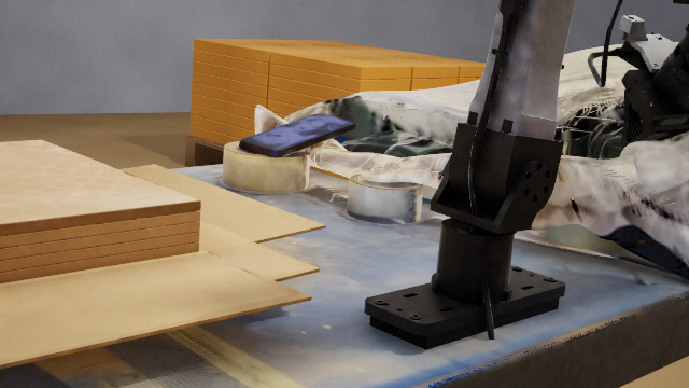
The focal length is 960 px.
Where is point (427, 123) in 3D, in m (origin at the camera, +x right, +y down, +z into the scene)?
(0.120, -0.102, 1.386)

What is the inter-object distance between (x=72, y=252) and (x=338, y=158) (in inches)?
20.26

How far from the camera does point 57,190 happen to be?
2.725 ft

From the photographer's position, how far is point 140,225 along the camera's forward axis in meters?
0.797

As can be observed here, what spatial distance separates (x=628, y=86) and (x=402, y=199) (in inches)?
11.09

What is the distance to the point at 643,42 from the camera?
3.516 ft

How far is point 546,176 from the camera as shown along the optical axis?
79.8 centimetres

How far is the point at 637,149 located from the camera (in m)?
1.013

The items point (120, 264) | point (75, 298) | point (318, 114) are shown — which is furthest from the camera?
point (318, 114)

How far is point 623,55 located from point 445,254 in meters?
0.411

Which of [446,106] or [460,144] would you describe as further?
[446,106]

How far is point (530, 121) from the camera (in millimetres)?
781

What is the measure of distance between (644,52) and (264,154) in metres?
0.478

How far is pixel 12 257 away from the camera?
28.57 inches

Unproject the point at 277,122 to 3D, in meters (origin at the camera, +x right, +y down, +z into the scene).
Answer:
(-0.093, -0.099, 1.332)

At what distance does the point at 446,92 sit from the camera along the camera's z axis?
1449 mm

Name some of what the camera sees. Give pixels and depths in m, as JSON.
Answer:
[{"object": "beige rectangular slab", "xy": [41, 191], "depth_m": 0.823}, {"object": "tape roll", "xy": [265, 177], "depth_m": 1.234}]

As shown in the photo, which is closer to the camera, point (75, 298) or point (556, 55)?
point (75, 298)
